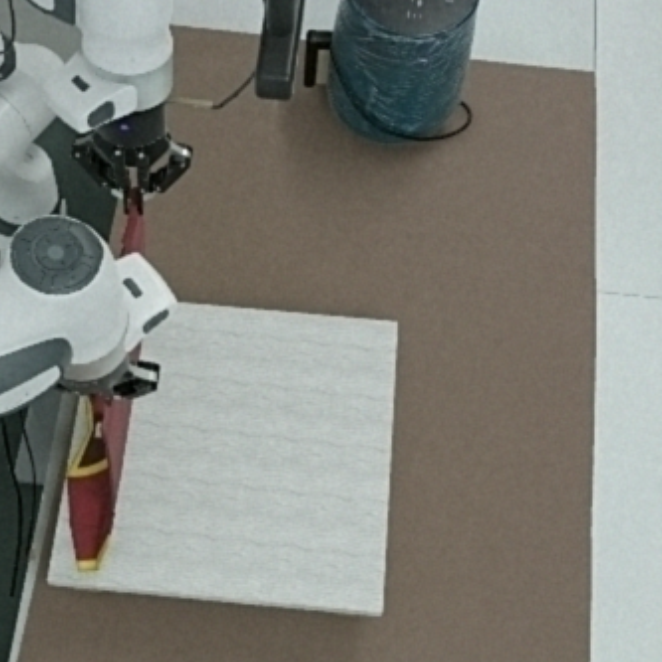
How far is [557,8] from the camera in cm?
217.2

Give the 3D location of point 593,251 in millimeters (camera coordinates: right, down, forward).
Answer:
(431, -127, 1901)

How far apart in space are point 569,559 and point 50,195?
98.0 cm

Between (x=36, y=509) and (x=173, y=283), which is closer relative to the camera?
(x=173, y=283)

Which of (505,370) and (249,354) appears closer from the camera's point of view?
(249,354)

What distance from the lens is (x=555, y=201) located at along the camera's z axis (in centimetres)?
195.2

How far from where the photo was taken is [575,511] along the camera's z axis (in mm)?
1668

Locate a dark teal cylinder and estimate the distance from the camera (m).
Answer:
[390, 30], 1.762 m

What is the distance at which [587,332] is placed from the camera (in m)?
1.82

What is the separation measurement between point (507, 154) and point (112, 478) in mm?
998

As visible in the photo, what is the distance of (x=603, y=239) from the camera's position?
6.310 ft

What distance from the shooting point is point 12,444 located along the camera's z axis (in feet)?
8.09

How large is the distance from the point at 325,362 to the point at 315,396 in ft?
0.19

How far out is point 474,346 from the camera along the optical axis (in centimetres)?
180.3

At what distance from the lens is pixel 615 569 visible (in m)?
1.63

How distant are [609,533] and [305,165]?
0.80 meters

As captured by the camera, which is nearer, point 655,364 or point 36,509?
point 655,364

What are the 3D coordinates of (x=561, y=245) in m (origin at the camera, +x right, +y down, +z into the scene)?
(0.380, -0.138, 1.907)
